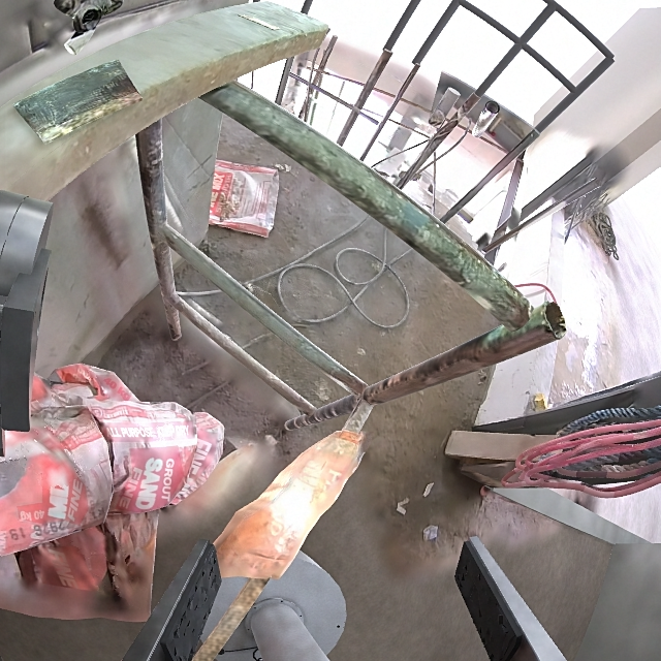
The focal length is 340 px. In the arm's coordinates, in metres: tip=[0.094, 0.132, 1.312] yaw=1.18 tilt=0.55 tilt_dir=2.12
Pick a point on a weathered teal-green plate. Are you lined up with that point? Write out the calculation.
Weathered teal-green plate: at (69, 98)
Where the gripper would land: (219, 463)
Offset right in the image ~ -0.211 m
Offset up in the image ~ 0.281 m
Image right, in the arm's axes = (cos(yaw), sin(yaw)) = (cos(1.18), sin(1.18)) = (0.381, 0.925)
Image up, in the arm's axes = (-sin(yaw), cos(yaw)) = (-0.925, 0.381)
Move = offset right * image right + offset up * image up = -0.211 * (0.381, 0.925) + 0.281 * (-0.925, 0.381) = (-0.340, -0.088) m
Goal = tip + move = (0.094, 0.132) + (-0.340, -0.088) = (-0.246, 0.044) m
Length of the move = sqrt((-0.340)**2 + (-0.088)**2) = 0.351 m
Lined up (within 0.02 m)? 0.351 >= 0.02, so no
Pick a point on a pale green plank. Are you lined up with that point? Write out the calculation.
Pale green plank: at (222, 46)
Where the gripper would land: (219, 463)
Offset right in the image ~ -0.105 m
Offset up in the image ~ 0.401 m
Image right, in the arm's axes = (cos(yaw), sin(yaw)) = (cos(1.18), sin(1.18)) = (0.381, 0.925)
Image up, in the arm's axes = (-sin(yaw), cos(yaw)) = (-0.925, 0.381)
Move = offset right * image right + offset up * image up = -0.105 * (0.381, 0.925) + 0.401 * (-0.925, 0.381) = (-0.411, 0.056) m
Goal = tip + move = (0.094, 0.132) + (-0.411, 0.056) = (-0.317, 0.188) m
Length of the move = sqrt((-0.411)**2 + 0.056**2) = 0.415 m
Lined up (within 0.02 m)? 0.415 >= 0.02, so no
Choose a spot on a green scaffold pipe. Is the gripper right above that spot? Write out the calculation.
Green scaffold pipe: at (468, 271)
Where the gripper would land: (219, 463)
Offset right in the image ~ 0.176 m
Offset up in the image ~ 0.218 m
Image right, in the arm's axes = (cos(yaw), sin(yaw)) = (cos(1.18), sin(1.18)) = (0.381, 0.925)
Image up, in the arm's axes = (-sin(yaw), cos(yaw)) = (-0.925, 0.381)
Move = offset right * image right + offset up * image up = 0.176 * (0.381, 0.925) + 0.218 * (-0.925, 0.381) = (-0.135, 0.246) m
Goal = tip + move = (0.094, 0.132) + (-0.135, 0.246) = (-0.041, 0.378) m
Length of the move = sqrt((-0.135)**2 + 0.246**2) = 0.281 m
Lined up (within 0.02 m)? 0.281 >= 0.02, so no
